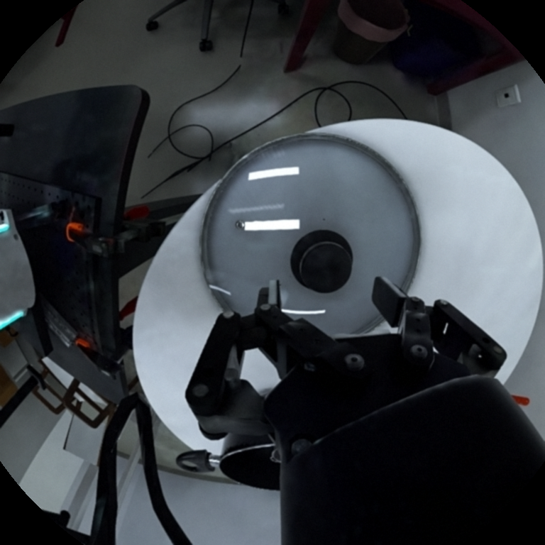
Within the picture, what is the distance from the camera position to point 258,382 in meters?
0.312

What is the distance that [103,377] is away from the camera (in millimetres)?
349

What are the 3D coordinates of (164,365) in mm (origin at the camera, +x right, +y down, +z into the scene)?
(-170, 146, 310)

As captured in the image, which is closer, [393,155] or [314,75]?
[393,155]

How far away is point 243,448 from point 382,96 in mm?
1263

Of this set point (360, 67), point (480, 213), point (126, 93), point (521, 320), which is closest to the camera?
point (126, 93)

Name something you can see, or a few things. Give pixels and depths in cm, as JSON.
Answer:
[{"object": "waste basket", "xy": [350, 42], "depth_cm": 51.6}, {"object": "swivel chair", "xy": [202, 47], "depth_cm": 62.9}]

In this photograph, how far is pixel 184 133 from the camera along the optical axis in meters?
0.833

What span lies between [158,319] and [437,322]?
30.5cm

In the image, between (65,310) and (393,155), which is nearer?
(393,155)

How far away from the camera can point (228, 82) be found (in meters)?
0.746

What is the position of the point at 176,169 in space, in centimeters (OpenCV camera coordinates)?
(-43.2, -46.4, 89.3)

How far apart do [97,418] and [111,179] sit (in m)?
1.333

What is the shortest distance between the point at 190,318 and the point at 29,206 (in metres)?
0.345

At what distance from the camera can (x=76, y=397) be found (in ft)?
3.298

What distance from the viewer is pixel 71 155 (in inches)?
7.61

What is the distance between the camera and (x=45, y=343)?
0.846ft

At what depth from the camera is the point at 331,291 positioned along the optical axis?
0.194 metres
